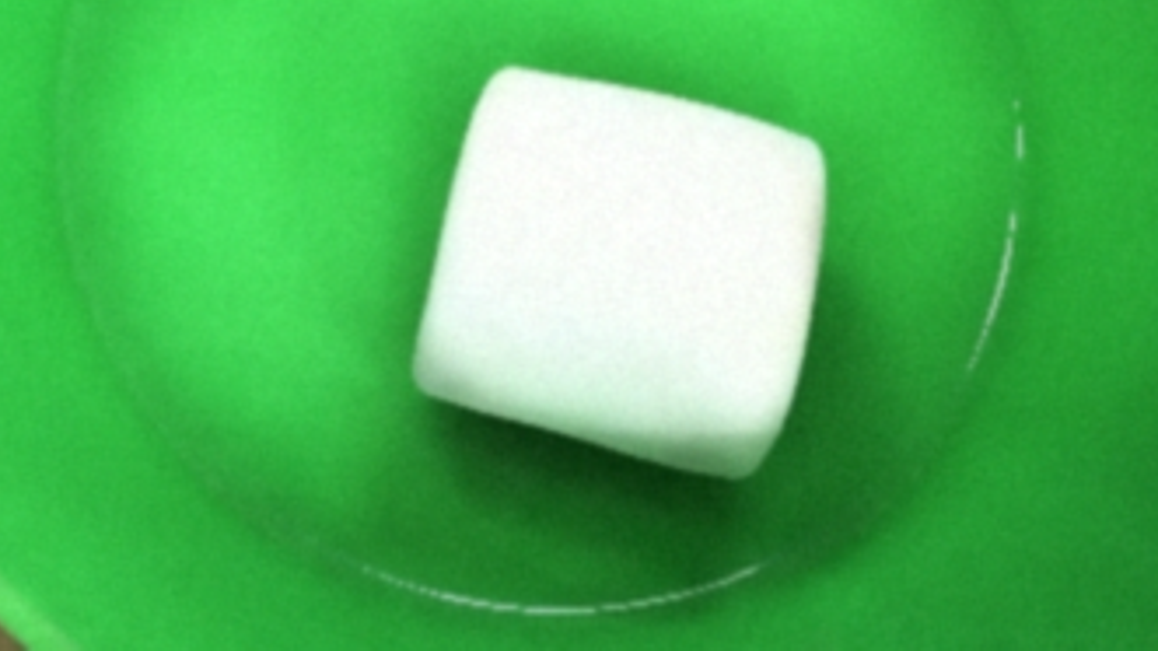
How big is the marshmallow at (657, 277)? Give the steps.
Real span: about 3.2 cm
Opposite edges: (444, 224), (811, 316)
Apparent span = sqrt((811 - 444)^2 + (316 - 224)^2) = 378 px
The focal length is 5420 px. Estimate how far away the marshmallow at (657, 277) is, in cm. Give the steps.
Depth = focal length * real span / apparent span = 5420 * 3.2 / 378 = 45.9 cm
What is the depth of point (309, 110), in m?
0.491
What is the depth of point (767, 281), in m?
0.461
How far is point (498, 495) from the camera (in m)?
0.480
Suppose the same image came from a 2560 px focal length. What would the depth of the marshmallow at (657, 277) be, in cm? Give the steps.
Depth = focal length * real span / apparent span = 2560 * 3.2 / 378 = 21.7 cm
